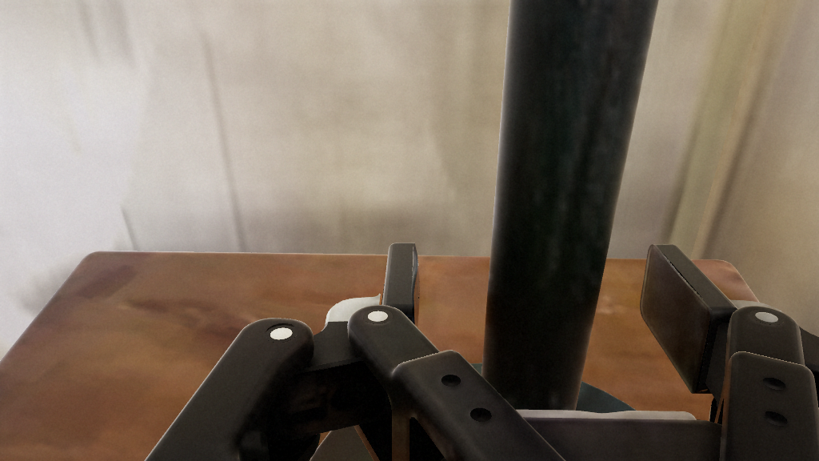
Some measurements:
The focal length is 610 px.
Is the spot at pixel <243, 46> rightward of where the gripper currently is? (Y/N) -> N
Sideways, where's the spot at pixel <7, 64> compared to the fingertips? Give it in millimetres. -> 301 millimetres left to line up with the spot at pixel <7, 64>.
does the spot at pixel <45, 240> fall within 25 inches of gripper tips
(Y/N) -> Y
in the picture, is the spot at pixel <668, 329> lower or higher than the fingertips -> In the picture, the spot at pixel <668, 329> appears lower than the fingertips.
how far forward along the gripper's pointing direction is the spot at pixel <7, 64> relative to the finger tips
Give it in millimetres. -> Roughly 253 millimetres ahead of the tips.
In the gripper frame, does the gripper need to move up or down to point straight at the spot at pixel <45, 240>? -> For pointing at the spot at pixel <45, 240>, the required vertical shift in the gripper frame is down.
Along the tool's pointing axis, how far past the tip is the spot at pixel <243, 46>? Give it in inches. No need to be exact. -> Close to 11 inches.
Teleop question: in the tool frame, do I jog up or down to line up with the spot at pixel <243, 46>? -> To aim directly at the spot at pixel <243, 46>, the end effector must shift, in its own frame, up.
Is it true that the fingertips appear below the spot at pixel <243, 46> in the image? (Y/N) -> Y.
